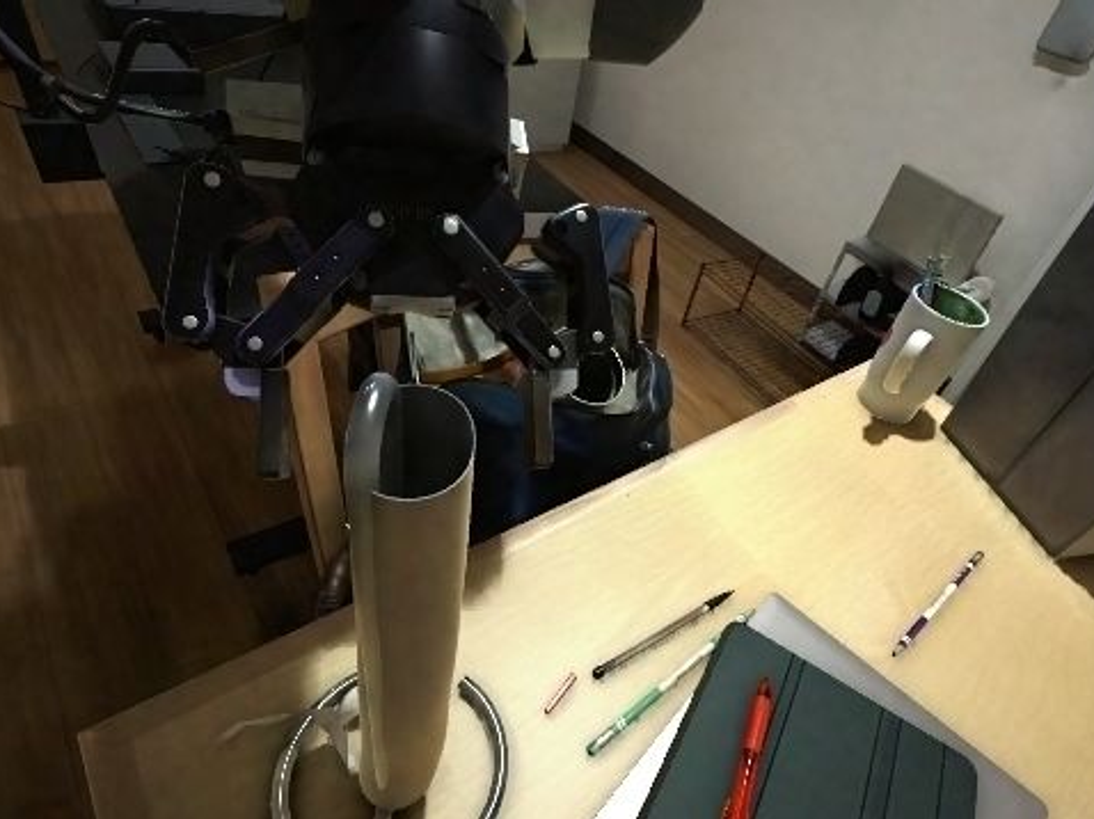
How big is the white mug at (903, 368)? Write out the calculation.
Real span ≈ 16.9 cm
Edge pixels: (870, 413), (960, 293)
Apparent span = √((960 − 870)² + (413 − 293)²) = 150 px
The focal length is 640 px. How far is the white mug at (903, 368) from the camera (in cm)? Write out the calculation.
Distance = focal length × real span ÷ apparent span = 640 × 16.9 ÷ 150 = 72.1 cm
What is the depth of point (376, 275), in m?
0.225
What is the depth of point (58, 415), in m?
1.444
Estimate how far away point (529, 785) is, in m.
0.402
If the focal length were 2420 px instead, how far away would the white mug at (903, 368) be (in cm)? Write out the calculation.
Distance = focal length × real span ÷ apparent span = 2420 × 16.9 ÷ 150 = 272.7 cm
